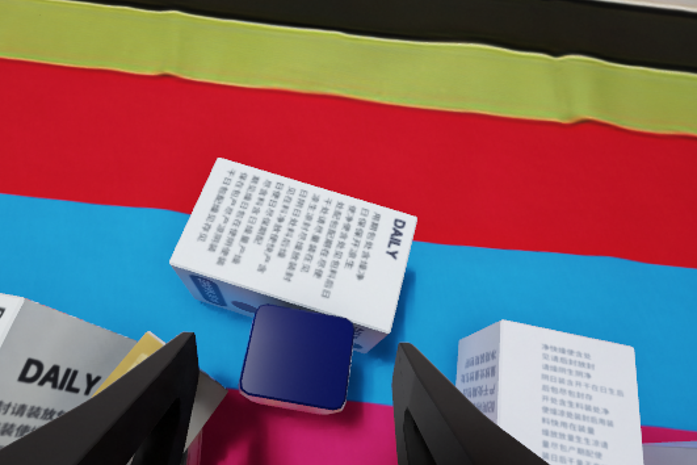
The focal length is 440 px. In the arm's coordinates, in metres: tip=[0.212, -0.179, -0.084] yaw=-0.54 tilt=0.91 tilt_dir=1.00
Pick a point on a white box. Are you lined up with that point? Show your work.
White box: at (355, 254)
Where the gripper would land, going straight down: (295, 360)
Gap right in the picture ≈ 0.016 m
Gap up in the picture ≈ 0.033 m
Picture right, in the arm's axes = (cos(yaw), sin(yaw)) = (cos(-0.54), sin(-0.54)) = (0.858, -0.514)
Picture up, in the arm's axes = (-sin(yaw), cos(yaw)) = (0.514, 0.858)
Move = gap right * picture right + gap up * picture up = 0.016 * (0.858, -0.514) + 0.033 * (0.514, 0.858) = (0.031, 0.020) m
Target = tip + move = (0.212, -0.179) + (0.031, 0.020) = (0.243, -0.159) m
Length of the move = sqrt(0.031^2 + 0.020^2) = 0.037 m
Lined up (within 0.02 m)? 0.037 >= 0.02, so no
